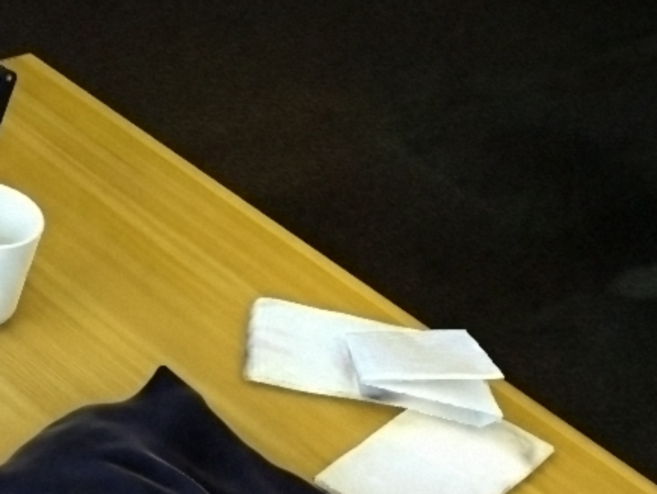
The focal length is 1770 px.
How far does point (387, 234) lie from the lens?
3.154 metres

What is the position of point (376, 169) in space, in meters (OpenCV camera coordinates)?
(0.091, -0.146, 3.345)

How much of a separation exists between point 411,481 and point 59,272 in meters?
0.356

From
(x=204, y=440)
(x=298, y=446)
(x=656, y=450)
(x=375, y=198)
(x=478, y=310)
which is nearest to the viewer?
(x=204, y=440)

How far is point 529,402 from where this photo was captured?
1513 millimetres

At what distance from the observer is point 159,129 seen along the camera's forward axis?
3.261m

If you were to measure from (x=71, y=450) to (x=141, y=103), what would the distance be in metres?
2.164

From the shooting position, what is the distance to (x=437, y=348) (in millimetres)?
1484

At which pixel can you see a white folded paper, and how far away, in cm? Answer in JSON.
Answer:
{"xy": [441, 390], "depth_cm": 143.8}

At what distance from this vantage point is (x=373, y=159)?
337.7 centimetres

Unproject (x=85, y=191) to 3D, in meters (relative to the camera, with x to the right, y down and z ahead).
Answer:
(-0.222, -0.051, 1.613)

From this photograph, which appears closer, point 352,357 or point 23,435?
point 23,435

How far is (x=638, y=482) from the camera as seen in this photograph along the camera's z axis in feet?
4.779

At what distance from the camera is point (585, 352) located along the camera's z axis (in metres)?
2.997

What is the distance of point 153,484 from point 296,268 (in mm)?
447

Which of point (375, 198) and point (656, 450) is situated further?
point (375, 198)

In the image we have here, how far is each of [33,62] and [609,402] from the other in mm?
1405

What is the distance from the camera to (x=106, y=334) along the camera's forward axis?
1.438 metres
